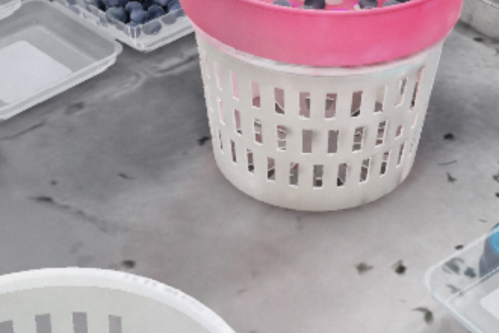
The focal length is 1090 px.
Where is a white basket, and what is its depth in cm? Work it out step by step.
Pixel: (319, 144)
Edges: (207, 112), (423, 120)
Apparent size = sqrt((423 - 207)^2 + (120 - 112)^2) = 216 px
Real size ≈ 14.3 cm
Distance = focal length * real size / apparent size = 1090 * 14.3 / 216 = 72.2 cm
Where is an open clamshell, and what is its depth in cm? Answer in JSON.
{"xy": [15, 46], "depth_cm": 86.1}
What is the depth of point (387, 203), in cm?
73.9
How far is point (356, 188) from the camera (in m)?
0.719
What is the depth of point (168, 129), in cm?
78.8
